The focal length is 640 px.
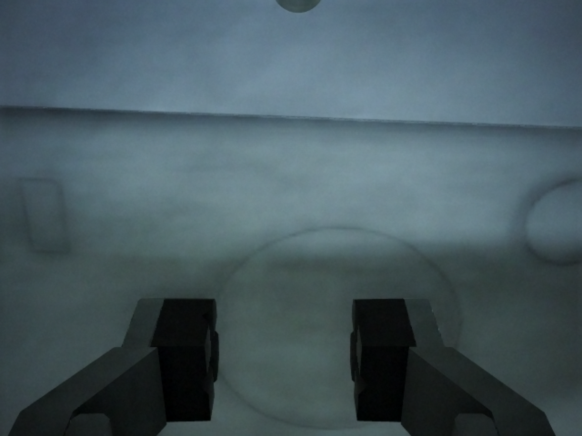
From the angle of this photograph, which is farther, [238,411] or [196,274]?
[238,411]

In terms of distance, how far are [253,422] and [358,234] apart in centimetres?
6.3

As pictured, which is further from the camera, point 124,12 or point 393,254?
point 393,254

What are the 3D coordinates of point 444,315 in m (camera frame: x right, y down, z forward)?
(0.037, 0.024, 0.156)

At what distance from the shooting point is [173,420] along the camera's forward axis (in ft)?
0.390

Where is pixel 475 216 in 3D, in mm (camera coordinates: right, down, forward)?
(41, 0, 143)

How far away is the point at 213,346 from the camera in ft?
0.416

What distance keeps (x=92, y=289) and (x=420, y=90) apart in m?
0.089

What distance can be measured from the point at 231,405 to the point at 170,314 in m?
0.060

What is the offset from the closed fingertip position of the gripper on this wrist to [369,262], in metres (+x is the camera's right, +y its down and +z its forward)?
(0.020, -0.011, 0.017)

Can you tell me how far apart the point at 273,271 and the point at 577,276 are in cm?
7.1

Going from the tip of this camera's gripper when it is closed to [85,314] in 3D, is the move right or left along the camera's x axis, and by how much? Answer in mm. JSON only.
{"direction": "left", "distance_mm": 49}

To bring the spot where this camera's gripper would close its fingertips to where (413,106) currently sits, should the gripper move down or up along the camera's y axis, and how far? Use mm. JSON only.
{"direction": "up", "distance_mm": 42}

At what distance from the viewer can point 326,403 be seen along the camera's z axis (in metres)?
0.169

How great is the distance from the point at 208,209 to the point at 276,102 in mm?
36

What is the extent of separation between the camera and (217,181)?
0.456 ft

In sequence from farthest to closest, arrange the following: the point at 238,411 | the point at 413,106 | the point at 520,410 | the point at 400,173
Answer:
1. the point at 238,411
2. the point at 400,173
3. the point at 413,106
4. the point at 520,410

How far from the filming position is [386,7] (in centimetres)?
10.9

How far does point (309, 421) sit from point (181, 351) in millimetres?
73

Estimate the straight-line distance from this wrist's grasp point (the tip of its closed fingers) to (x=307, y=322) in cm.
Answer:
2.6

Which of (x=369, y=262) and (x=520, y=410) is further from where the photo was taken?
(x=369, y=262)

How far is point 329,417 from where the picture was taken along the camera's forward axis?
171 millimetres

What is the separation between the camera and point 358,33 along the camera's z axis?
0.111m

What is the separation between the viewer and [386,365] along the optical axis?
0.113 m

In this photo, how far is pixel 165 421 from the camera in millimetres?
118

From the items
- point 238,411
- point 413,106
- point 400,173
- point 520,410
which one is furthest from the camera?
point 238,411

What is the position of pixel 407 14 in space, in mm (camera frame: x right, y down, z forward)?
(20, -35, 109)
